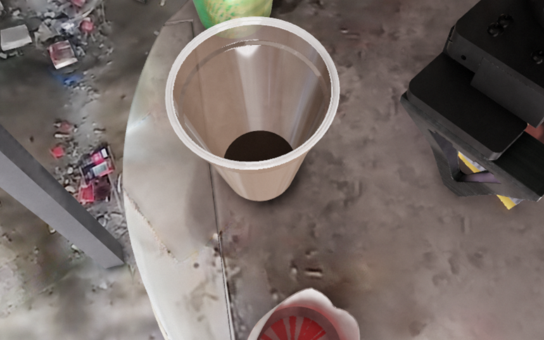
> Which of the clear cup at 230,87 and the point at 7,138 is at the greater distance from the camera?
The point at 7,138.
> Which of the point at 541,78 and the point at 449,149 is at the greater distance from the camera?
The point at 449,149.
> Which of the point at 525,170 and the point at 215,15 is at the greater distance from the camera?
The point at 215,15.
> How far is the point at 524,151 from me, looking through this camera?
About 21.6cm.
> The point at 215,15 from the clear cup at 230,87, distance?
About 7.5cm.
